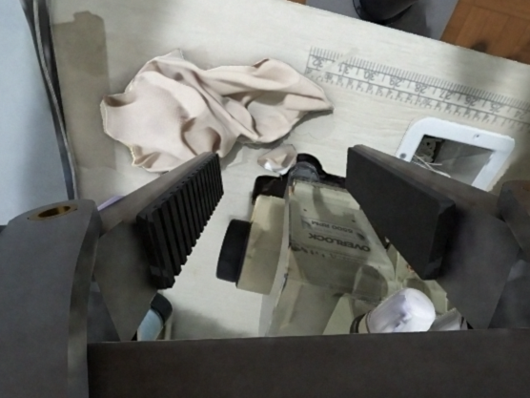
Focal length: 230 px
Prompt: Should you shift left or right to be lined up with the black sewing machine handwheel?
Response: left

Prompt: Tell me how the hand must move, in its own frame, to be at the spot at pixel (224,226). Use millimeters. Digits only. Count right and down and forward as positive.
Response: -70, 121, 151

Prompt: lateral/vertical alignment correction for the spot at pixel (443,114)
Use millimeters. Digits only. Positive means right and down.
Response: 163, -20

